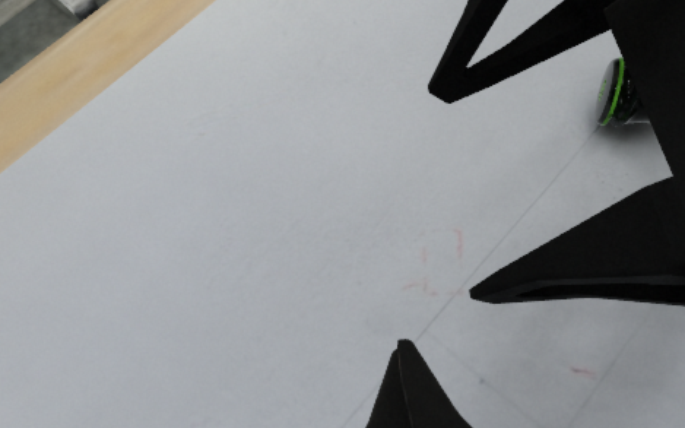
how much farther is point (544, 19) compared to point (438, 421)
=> The offset in depth of point (544, 19) relative to point (438, 421) is 12 centimetres.
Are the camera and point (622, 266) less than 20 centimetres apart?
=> Yes
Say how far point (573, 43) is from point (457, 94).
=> The distance from point (573, 43) to point (457, 94) is 5 centimetres.
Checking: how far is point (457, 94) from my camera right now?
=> Measured from the camera, point (457, 94) is 21 centimetres away.
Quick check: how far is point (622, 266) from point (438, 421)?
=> The estimated distance from point (438, 421) to point (622, 266) is 6 centimetres.
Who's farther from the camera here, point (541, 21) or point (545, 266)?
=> Comparing how far point (541, 21) and point (545, 266) are from the camera, the farther is point (541, 21).
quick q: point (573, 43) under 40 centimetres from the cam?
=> Yes
